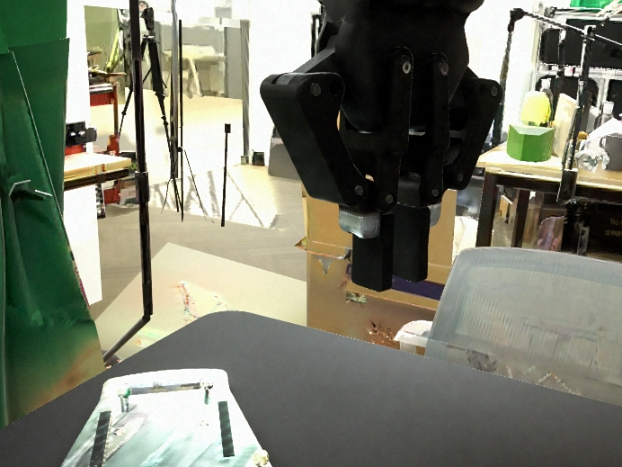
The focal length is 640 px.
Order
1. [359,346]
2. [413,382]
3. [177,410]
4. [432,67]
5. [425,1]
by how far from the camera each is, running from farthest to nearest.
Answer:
1. [359,346]
2. [413,382]
3. [177,410]
4. [432,67]
5. [425,1]

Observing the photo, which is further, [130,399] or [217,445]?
[130,399]

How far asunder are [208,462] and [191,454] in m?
0.021

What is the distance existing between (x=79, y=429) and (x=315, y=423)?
9.05 inches

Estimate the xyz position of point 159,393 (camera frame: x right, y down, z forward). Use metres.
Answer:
(-0.154, 0.164, 0.679)

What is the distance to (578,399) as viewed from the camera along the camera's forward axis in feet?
2.347

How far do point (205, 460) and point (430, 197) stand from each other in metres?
0.379

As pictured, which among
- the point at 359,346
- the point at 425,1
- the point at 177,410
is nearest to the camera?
the point at 425,1

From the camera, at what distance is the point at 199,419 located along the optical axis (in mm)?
634

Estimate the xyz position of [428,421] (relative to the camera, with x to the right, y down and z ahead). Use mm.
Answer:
(124, 198, 671)

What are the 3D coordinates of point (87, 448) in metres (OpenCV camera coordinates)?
(-0.196, 0.190, 0.590)

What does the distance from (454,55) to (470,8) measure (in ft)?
0.092

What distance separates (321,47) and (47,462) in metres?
0.502

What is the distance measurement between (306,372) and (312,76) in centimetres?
57.0

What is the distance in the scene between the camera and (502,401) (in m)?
0.710

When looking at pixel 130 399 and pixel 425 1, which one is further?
pixel 130 399

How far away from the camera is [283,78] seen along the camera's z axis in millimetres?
253

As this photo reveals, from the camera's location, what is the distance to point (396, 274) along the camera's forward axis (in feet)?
1.052

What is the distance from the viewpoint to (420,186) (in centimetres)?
30.3

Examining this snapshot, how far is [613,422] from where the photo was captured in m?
0.672

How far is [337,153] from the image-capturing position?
0.846ft

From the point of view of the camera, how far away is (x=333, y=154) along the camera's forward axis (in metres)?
0.256

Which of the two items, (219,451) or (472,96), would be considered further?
(219,451)
